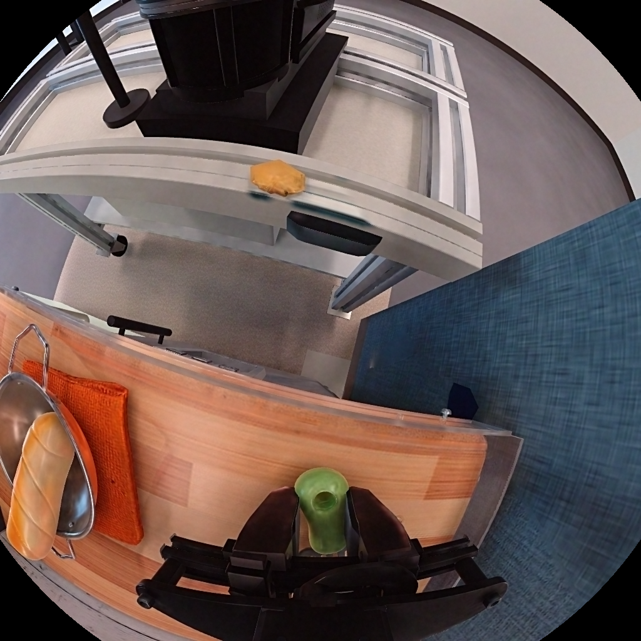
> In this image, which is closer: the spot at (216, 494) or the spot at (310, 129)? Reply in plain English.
The nearer one is the spot at (216, 494).
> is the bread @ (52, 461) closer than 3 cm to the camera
nope
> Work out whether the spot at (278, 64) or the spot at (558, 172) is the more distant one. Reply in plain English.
That's the spot at (558, 172).
